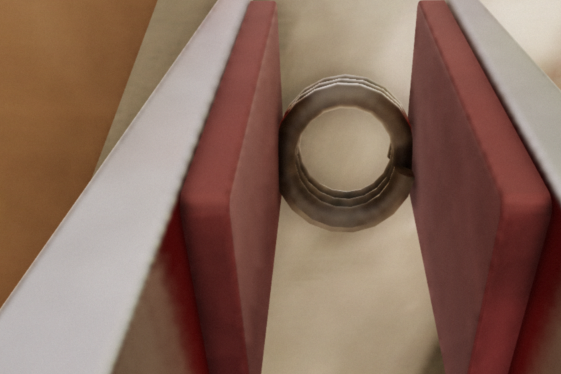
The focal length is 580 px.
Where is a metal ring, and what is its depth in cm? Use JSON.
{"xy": [307, 195], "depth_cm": 7.2}
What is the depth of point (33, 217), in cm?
11.3
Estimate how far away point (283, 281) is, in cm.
11.3
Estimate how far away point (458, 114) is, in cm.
4.7
